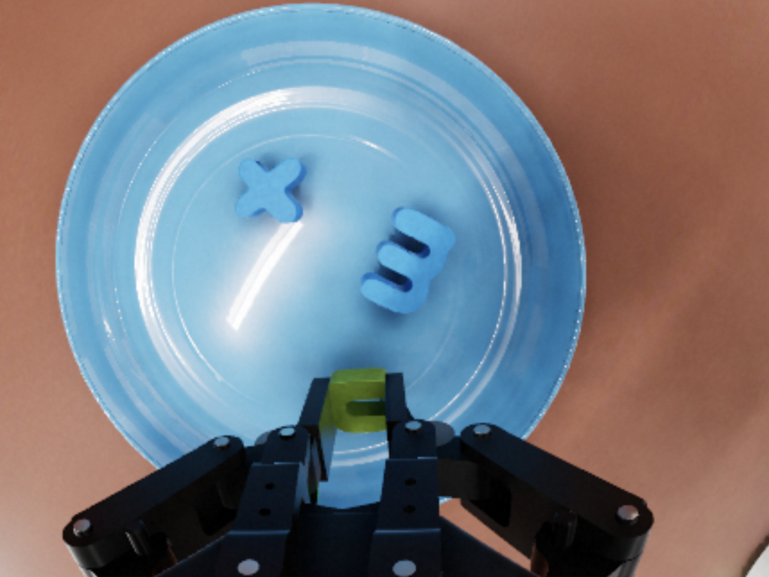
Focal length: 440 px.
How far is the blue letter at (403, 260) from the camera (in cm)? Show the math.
Real span: about 2.3 cm
Edges: (376, 247), (434, 275)
Apparent span = sqrt((434 - 376)^2 + (275 - 247)^2) = 64 px
Depth = focal length * real span / apparent span = 440 * 2.3 / 64 = 15.8 cm
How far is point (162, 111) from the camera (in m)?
0.15
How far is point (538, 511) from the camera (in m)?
0.08
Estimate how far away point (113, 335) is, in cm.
16.3
